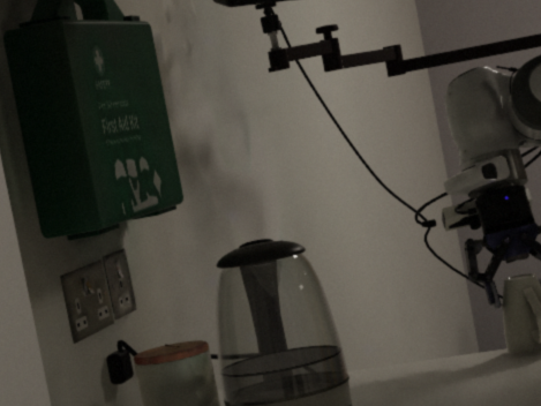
### camera to the point at [270, 9] distance pls
Measure in meters. No need to be exact.
2.7

### Report the depth value at the round brown lid near [193, 347]. Measure in meters. No need to be exact.
2.1

### How far does the camera sit from the glass kettle near [286, 350], in meters? No need to be exact.
2.0

### Need depth of the white cup near [526, 320] from the camera. Measure in meters. No need to be exact.
2.3

### In this image, is the point at [159, 113] over 4.9 metres away from the camera? Answer yes or no.
No.

### the depth at the point at [19, 144], in meters? No need to be exact.
2.0

### How far is the white cup near [526, 320] away from the glass kettle near [286, 350], in meters? No need to be exact.
0.5

